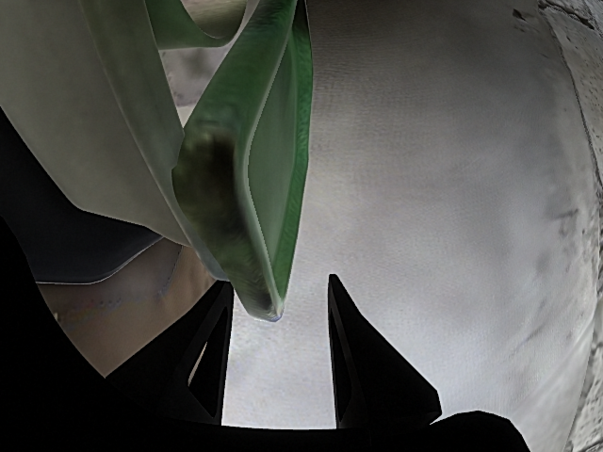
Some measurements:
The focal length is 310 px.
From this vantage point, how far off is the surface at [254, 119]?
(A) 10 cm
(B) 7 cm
B
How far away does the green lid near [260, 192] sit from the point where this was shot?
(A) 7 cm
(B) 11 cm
B
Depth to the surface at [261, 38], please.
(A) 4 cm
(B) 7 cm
B
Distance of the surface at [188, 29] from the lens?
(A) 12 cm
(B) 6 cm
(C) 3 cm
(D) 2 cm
B
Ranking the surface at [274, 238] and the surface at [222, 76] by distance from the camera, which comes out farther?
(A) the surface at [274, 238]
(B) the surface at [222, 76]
A
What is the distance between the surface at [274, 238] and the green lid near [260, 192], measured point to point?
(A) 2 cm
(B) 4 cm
B
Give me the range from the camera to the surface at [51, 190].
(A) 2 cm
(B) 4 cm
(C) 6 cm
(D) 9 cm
D
